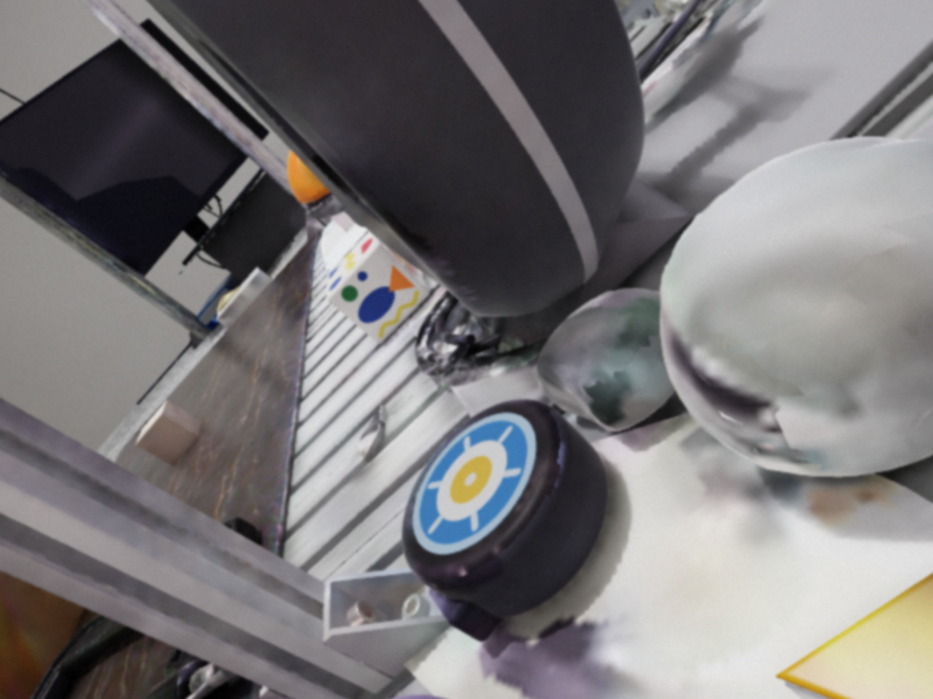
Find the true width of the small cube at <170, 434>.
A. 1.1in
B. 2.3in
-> B
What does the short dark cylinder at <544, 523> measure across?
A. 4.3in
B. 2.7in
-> B
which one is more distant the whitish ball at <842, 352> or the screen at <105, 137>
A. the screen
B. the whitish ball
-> A
